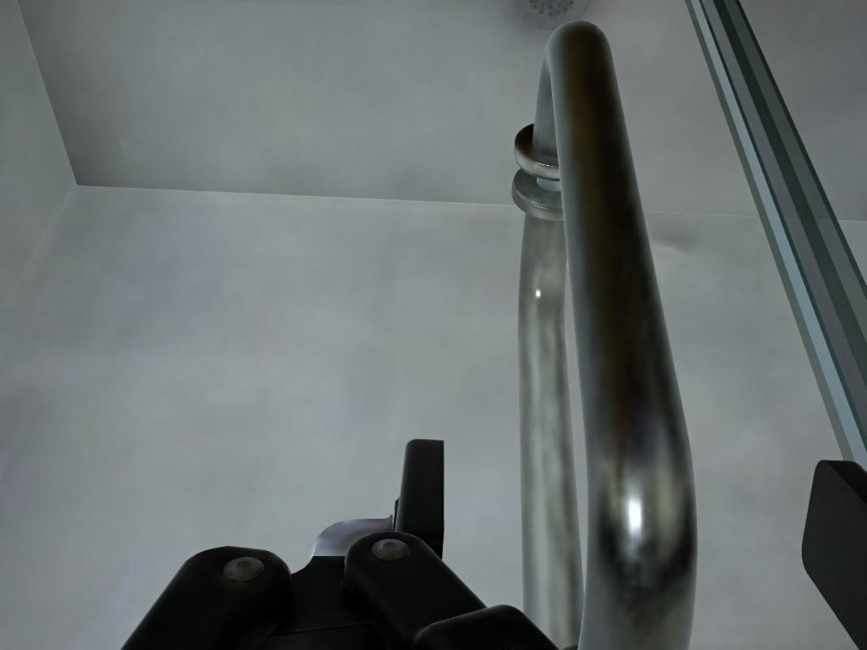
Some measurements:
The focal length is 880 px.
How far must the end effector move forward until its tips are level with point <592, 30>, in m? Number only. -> 0.118
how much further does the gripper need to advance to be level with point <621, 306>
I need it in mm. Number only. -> 13
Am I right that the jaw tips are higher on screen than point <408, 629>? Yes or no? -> yes
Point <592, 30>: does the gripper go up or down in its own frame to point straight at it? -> up
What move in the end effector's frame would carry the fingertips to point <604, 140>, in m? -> 0.005 right, 0.059 up, 0.066 forward
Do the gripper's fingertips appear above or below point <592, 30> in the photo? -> below
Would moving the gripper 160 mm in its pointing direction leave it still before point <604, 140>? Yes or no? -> no
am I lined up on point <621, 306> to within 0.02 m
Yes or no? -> no
